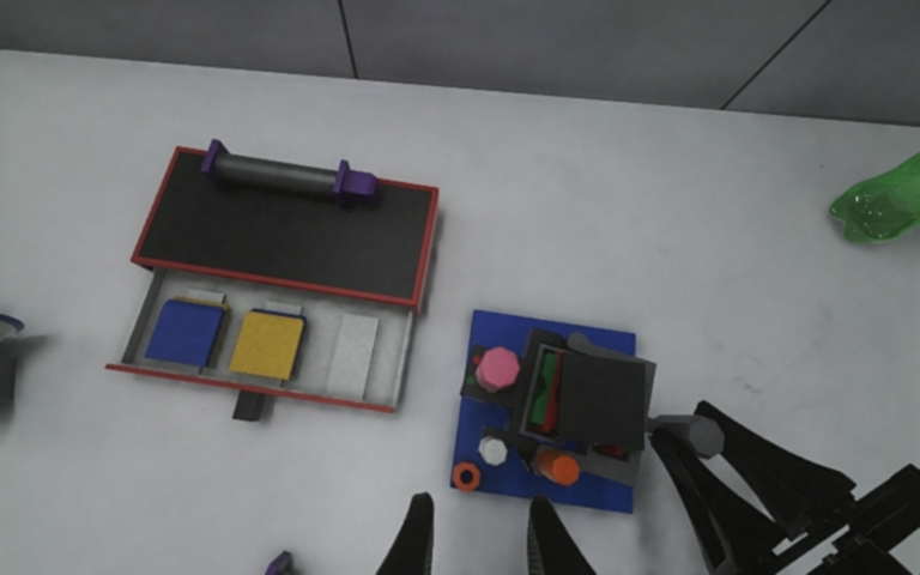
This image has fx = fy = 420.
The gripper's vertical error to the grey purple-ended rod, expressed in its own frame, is 0.12 m up.
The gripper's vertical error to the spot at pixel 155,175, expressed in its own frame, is 0.12 m up.
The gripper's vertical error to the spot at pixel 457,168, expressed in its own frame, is 0.12 m up.
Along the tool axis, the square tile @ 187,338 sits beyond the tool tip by 0.21 m.
